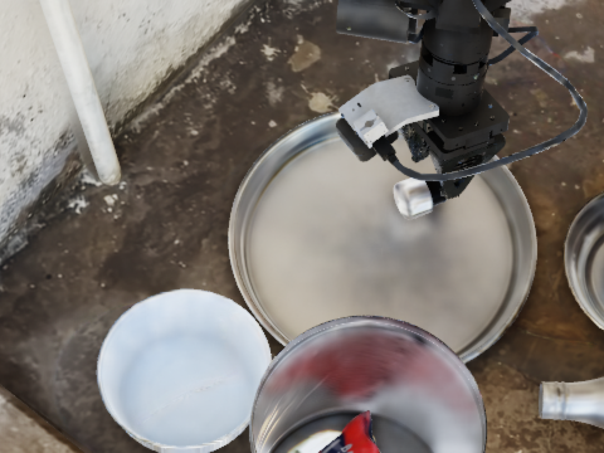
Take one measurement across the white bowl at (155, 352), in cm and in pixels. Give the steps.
Real span: about 14.7 cm
Opposite edges: (151, 449), (208, 291)
Apparent span = sqrt((208 - 151)^2 + (449 - 291)^2) = 168 px
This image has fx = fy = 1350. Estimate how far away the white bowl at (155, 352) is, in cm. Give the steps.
Distance from the camera = focal length * real span / apparent span = 1350 * 14.7 / 168 = 118.1 cm
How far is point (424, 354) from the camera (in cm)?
104.0
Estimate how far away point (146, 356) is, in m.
1.183
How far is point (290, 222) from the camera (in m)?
1.261
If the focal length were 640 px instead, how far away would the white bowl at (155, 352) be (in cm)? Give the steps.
Distance from the camera = focal length * real span / apparent span = 640 * 14.7 / 168 = 56.0 cm
